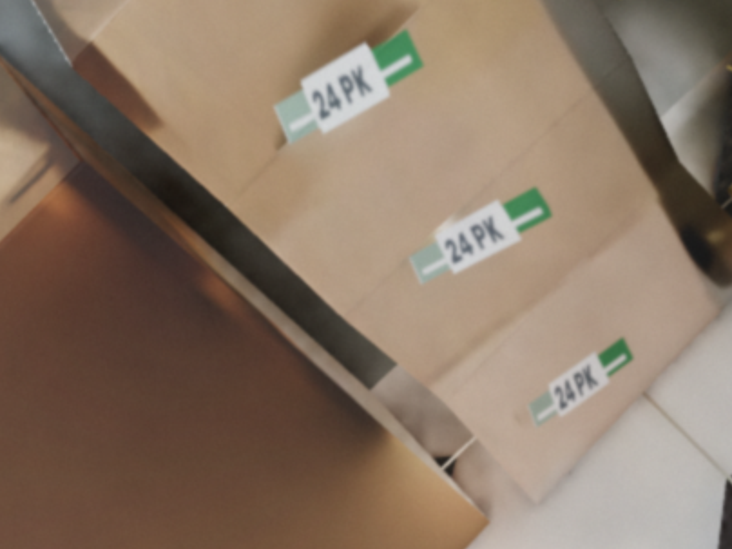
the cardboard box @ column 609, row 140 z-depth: 112.3 cm
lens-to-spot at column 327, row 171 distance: 101.0 cm
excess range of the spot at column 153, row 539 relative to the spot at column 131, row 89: 18.0 cm
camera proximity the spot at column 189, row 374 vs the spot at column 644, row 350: the spot at column 189, row 374
